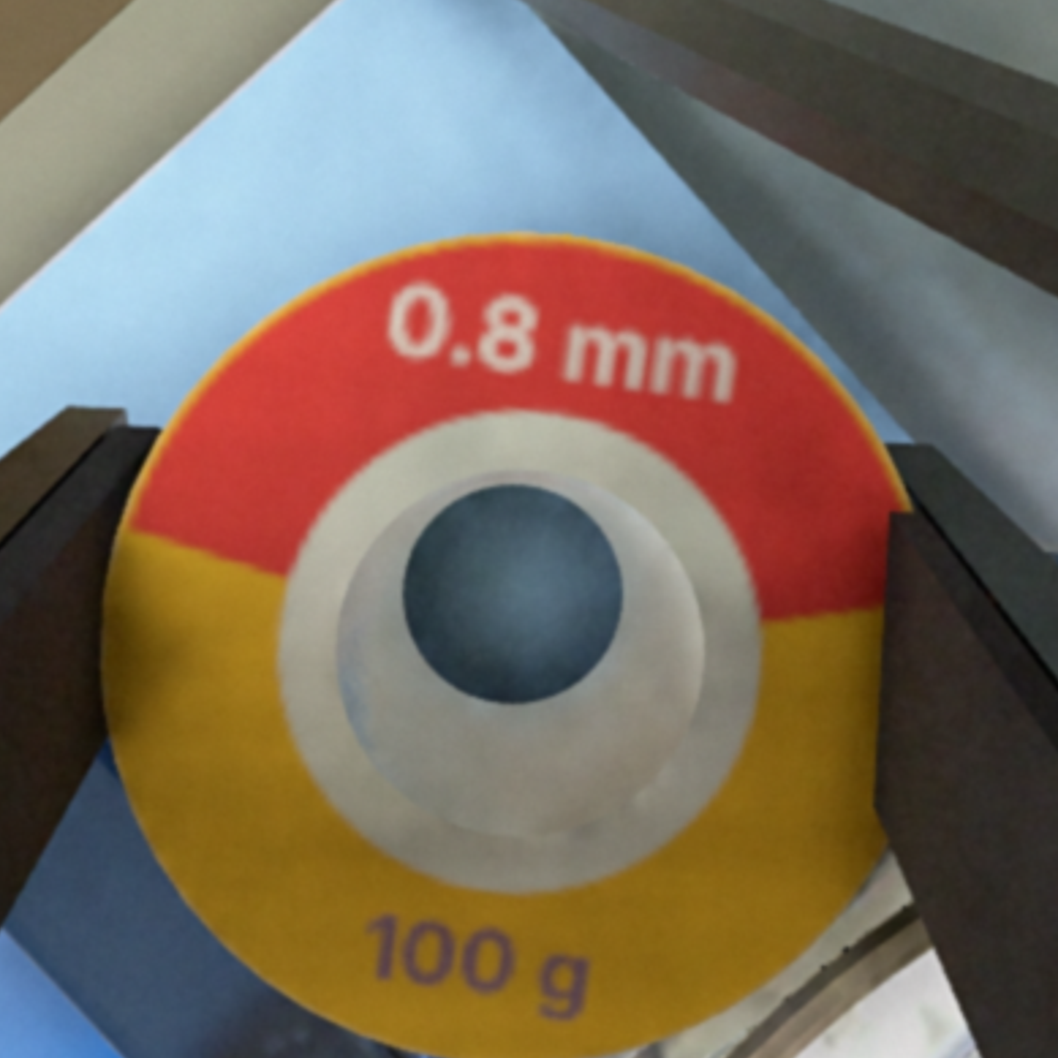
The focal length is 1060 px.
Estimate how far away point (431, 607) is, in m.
0.110
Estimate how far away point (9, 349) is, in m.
0.109
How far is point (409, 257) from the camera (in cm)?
6.2
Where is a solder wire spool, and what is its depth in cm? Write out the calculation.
Position in the image: (311, 817)
Edges: (103, 618), (881, 675)
Apparent size = √((881 - 103)² + (675 - 618)²) = 780 px
Real size ≈ 4.6 cm
Depth = focal length × real size / apparent size = 1060 × 4.6 / 780 = 6.3 cm
